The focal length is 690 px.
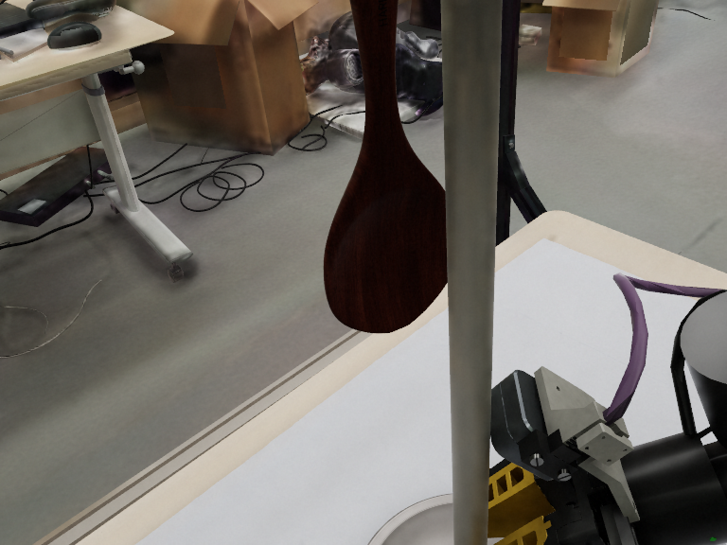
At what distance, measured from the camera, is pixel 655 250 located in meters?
0.780

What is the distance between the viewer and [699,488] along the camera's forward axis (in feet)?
1.108

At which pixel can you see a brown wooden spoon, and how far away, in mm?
[381, 255], 340 mm

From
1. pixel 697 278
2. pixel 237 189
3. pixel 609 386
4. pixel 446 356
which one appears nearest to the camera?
pixel 609 386

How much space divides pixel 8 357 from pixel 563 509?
5.339 feet

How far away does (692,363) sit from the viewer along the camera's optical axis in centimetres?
30.1

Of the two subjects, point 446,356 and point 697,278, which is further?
point 697,278

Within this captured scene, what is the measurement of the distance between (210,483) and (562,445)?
0.359 m

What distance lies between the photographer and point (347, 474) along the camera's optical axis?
0.548 metres

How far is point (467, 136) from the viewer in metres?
0.235

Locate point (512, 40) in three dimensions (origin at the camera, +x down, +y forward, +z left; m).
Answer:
(-0.488, 1.459, -0.313)

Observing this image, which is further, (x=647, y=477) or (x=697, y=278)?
(x=697, y=278)

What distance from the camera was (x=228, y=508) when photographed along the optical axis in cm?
53.2

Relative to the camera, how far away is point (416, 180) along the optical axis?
0.315 meters

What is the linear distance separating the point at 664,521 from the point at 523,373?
0.325 feet

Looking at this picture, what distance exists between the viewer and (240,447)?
0.607 metres

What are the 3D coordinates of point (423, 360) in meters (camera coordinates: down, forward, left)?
(0.081, 0.642, -0.056)

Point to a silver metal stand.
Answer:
[482, 74]

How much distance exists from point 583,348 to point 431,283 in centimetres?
33.0
